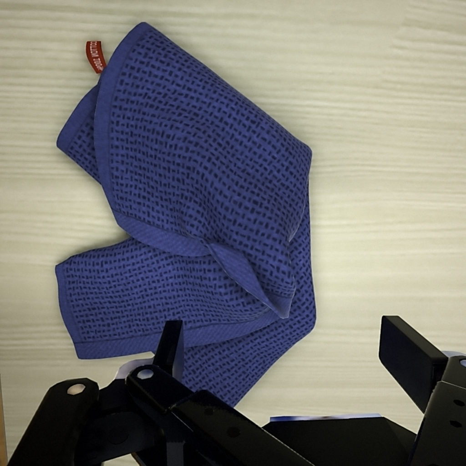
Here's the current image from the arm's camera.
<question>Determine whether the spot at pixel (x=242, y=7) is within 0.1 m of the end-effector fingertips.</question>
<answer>No</answer>
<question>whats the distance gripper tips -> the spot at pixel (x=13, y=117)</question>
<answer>That's about 0.223 m.</answer>
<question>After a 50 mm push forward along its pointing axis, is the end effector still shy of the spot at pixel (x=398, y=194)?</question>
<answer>Yes</answer>
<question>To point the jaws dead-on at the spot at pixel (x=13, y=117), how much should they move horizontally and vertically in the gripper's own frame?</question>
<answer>The gripper should go 0.166 m to the left and 0.106 m up.</answer>
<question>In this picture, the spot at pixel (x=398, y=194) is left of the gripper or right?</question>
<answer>Right, that's it.</answer>
